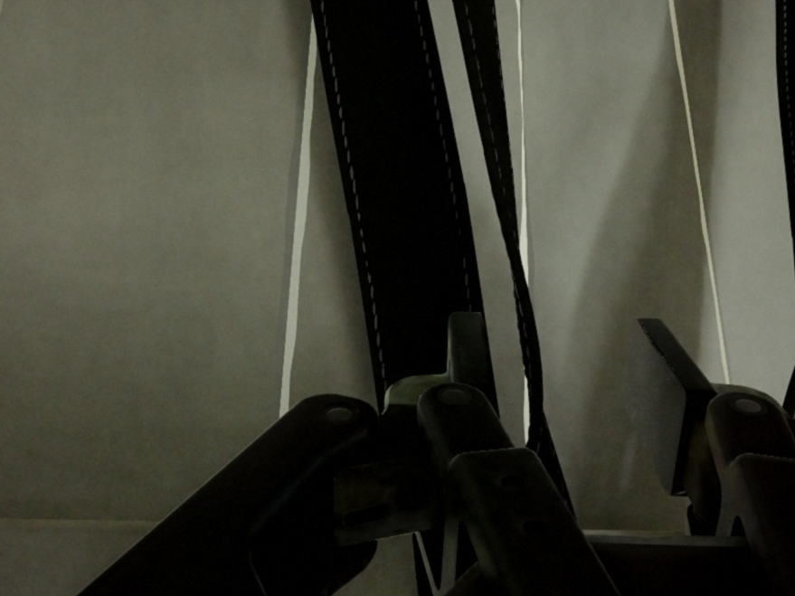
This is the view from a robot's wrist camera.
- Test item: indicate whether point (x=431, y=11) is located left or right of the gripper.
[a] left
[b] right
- [a]
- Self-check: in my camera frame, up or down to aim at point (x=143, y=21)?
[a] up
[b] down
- [a]
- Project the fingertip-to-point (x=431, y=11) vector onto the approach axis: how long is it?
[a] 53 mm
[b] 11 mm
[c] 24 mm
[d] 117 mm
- [d]
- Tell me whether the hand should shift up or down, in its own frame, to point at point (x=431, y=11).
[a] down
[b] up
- [b]
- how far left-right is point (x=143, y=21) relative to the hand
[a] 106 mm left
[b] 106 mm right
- [a]
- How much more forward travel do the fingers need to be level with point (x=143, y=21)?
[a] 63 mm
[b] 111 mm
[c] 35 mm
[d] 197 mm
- [a]
